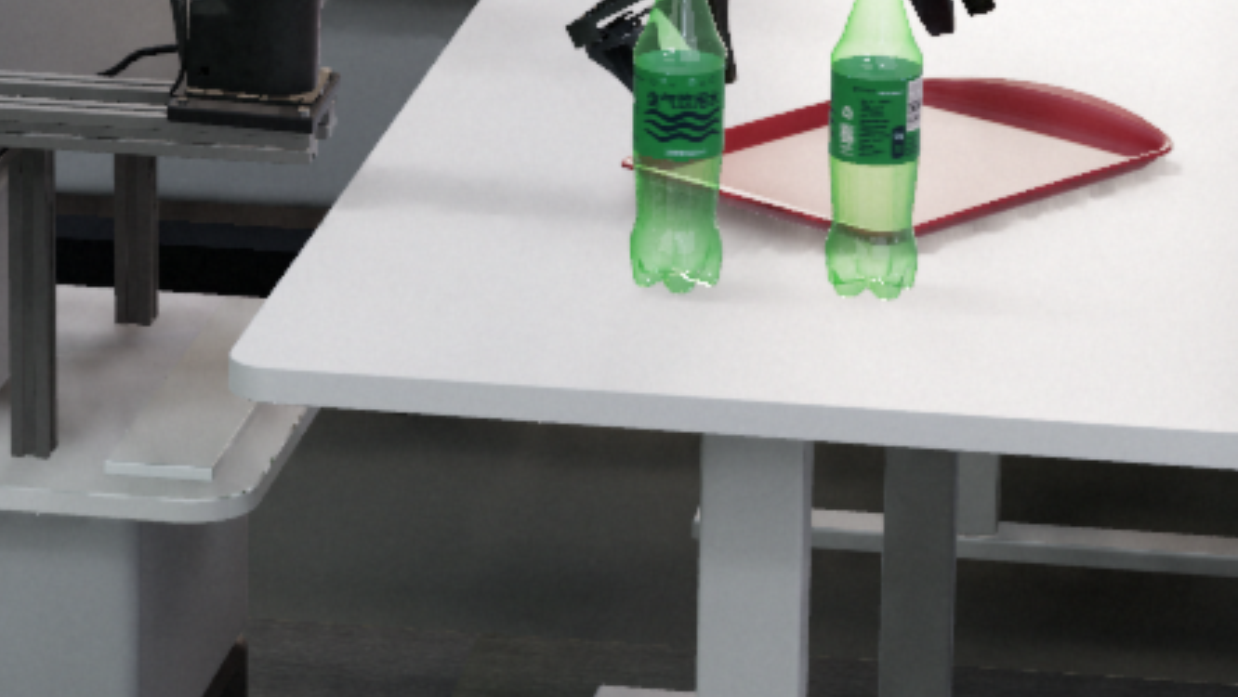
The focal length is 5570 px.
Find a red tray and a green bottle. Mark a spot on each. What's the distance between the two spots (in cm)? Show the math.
Red tray: pixel (968, 140), depth ≈ 416.5 cm
Green bottle: pixel (890, 48), depth ≈ 374.7 cm
Gap across the image ≈ 12.4 cm
Depth gap = 416.5 - 374.7 = 41.8 cm
Straight-line distance = √(gap across the image² + depth gap²) = √(12.4² + 41.8²) = 43.6 cm
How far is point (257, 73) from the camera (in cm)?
400.7
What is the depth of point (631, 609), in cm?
532.4
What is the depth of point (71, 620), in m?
4.283
